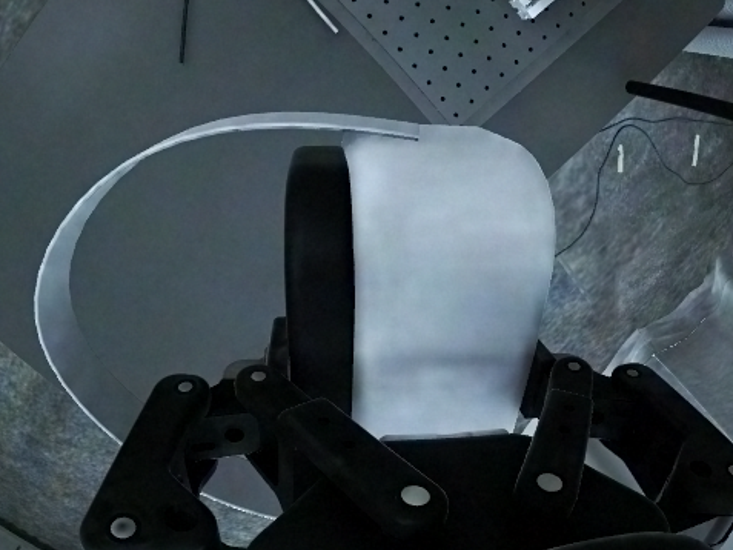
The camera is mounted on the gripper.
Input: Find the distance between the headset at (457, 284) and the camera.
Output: around 12.0 centimetres
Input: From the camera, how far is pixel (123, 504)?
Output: around 6.9 centimetres
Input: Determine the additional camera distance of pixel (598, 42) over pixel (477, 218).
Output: around 40.2 centimetres
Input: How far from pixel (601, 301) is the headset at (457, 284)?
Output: around 179.6 centimetres
